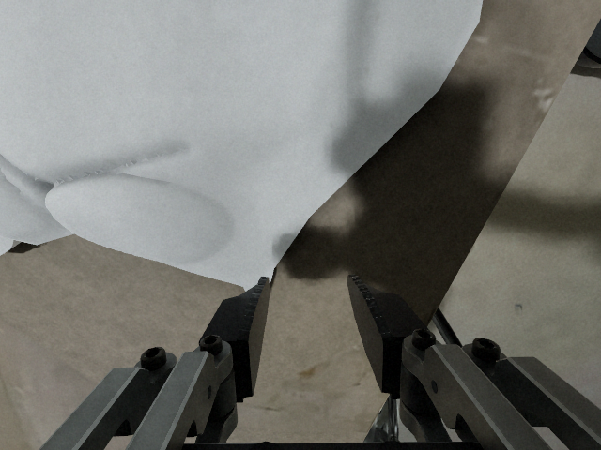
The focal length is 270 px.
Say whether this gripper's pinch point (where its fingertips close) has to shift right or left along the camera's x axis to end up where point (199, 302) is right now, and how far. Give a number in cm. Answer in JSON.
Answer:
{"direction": "left", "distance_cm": 7.7}

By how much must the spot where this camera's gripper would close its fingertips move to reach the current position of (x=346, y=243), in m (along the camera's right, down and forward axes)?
(0.026, -0.018, 0.043)

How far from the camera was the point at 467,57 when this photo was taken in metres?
0.136

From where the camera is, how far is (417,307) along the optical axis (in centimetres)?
20.5

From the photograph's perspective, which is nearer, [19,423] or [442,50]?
[442,50]

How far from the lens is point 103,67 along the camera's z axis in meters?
0.080

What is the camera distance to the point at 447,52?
4.81 inches

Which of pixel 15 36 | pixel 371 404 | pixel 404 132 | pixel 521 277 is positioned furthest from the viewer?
pixel 521 277

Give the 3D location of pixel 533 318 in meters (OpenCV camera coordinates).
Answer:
(0.811, 0.326, 0.979)

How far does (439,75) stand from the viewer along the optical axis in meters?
0.128

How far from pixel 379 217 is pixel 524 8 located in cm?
11.7

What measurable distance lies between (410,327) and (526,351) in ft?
4.394

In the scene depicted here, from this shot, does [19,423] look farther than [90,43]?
Yes

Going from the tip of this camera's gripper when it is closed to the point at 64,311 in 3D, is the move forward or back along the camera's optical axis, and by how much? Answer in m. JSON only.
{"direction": "forward", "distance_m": 0.061}

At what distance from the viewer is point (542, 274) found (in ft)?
2.946

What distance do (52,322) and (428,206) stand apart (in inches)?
11.03

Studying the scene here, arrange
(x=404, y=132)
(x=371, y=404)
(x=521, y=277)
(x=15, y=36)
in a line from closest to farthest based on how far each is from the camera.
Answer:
(x=15, y=36)
(x=404, y=132)
(x=371, y=404)
(x=521, y=277)

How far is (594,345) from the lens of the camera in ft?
3.431

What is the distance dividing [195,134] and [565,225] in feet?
3.572

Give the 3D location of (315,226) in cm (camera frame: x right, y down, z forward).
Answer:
(0.9, 0.1, 17.3)

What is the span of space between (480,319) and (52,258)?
1.164 metres

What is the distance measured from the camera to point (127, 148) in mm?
92

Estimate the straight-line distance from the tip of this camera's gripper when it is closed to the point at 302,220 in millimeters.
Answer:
38

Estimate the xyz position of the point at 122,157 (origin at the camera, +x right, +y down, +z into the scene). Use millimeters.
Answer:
(-62, -24, 93)

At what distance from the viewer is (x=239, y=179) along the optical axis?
0.412ft

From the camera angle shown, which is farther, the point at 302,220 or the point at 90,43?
the point at 302,220

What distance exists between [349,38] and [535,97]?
4.57 inches
